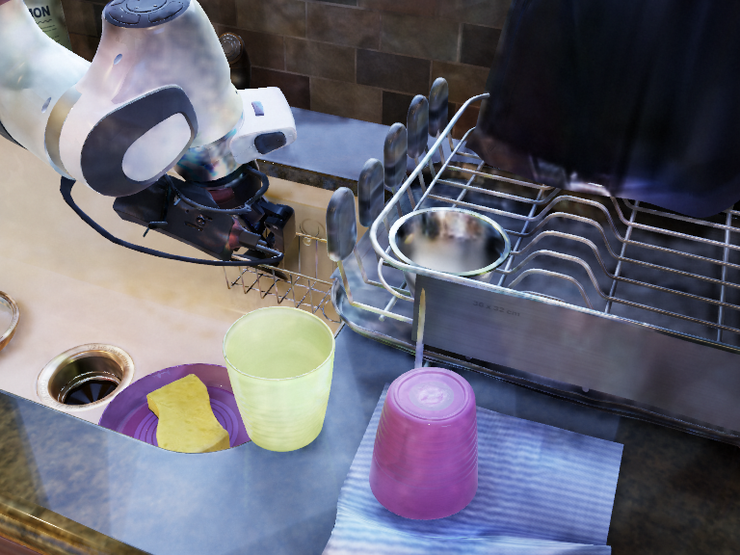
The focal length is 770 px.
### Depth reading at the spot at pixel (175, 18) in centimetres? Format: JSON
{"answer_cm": 61.5}

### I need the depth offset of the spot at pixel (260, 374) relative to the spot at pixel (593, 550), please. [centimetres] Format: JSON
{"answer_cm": 12.8}

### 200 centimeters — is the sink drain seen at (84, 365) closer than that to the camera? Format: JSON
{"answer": true}

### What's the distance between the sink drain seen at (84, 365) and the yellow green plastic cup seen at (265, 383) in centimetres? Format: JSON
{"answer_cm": 56.8}

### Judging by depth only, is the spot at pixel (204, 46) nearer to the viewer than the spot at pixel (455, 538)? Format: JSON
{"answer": false}

